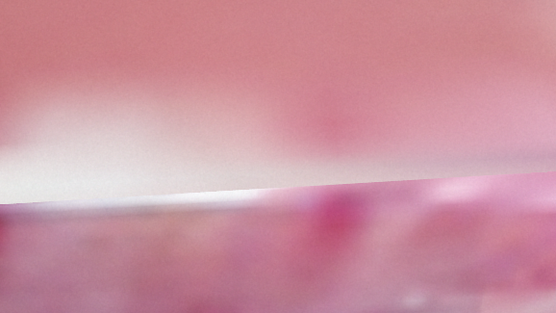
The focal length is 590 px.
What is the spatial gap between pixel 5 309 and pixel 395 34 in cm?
10.7

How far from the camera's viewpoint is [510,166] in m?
0.104

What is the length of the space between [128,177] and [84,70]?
42 millimetres

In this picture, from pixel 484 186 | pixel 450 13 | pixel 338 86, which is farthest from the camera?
pixel 450 13

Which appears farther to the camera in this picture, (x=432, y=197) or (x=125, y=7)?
(x=125, y=7)

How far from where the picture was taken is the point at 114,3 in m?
0.164

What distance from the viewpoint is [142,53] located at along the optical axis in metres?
0.142

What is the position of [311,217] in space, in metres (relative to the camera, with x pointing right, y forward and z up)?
(0.006, 0.109, -0.011)

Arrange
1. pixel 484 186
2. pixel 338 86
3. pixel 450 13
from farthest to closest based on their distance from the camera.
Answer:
1. pixel 450 13
2. pixel 338 86
3. pixel 484 186

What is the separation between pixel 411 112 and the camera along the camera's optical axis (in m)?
0.118

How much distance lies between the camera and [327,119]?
0.386 ft

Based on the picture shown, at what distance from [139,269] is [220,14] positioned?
0.071 m

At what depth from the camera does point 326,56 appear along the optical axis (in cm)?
13.6

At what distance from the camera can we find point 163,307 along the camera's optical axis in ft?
0.416

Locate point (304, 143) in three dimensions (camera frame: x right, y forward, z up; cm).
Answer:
(0.5, 11.3, 0.2)

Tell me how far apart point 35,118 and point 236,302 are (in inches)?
2.26

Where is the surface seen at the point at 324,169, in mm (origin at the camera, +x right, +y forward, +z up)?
(8, 107, -2)

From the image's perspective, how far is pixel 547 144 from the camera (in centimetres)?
10.7

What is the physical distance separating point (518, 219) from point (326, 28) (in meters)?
0.065

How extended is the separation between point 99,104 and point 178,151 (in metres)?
0.026

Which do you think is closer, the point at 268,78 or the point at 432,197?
the point at 432,197

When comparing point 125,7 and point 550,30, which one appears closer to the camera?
point 550,30

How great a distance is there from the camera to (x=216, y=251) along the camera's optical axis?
115mm
